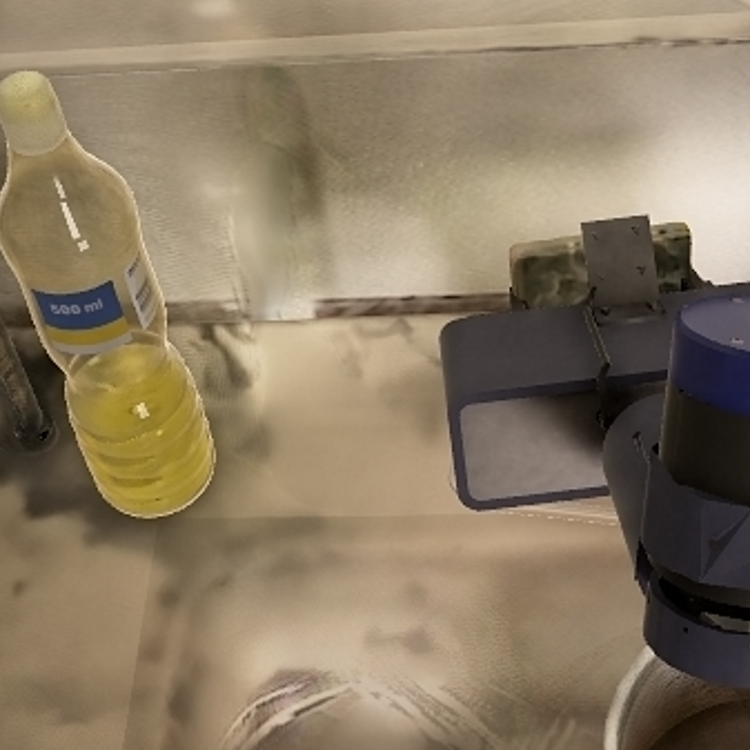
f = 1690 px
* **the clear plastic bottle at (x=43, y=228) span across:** 56 mm
